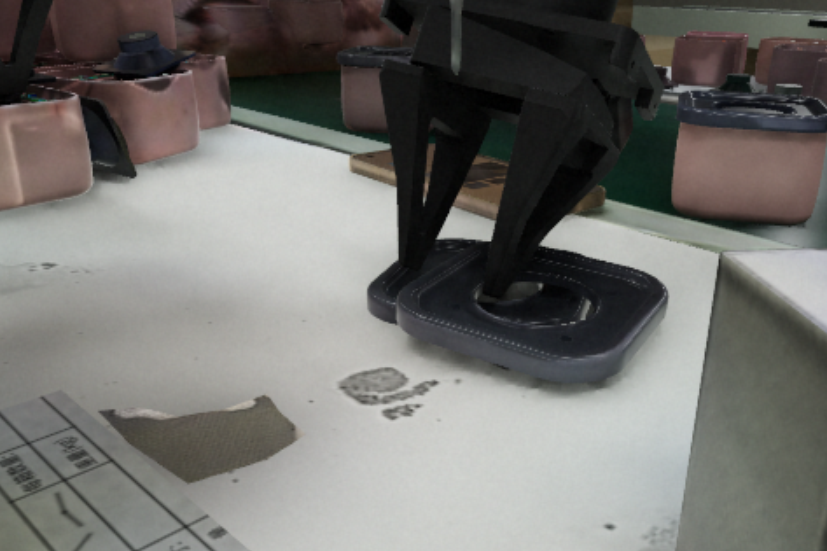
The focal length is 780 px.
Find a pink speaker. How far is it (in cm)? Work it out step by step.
Pixel: (771, 149)
Edge pixels: (675, 152), (823, 162)
Size in pixels = sqrt((823 - 675)^2 + (162 - 152)^2) = 148 px
Real size ≈ 8.3 cm
Distance = focal length * real size / size in pixels = 780 * 8.3 / 148 = 43.7 cm
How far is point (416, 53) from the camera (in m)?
0.289
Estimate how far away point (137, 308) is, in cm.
31.4
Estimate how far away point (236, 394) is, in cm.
25.3
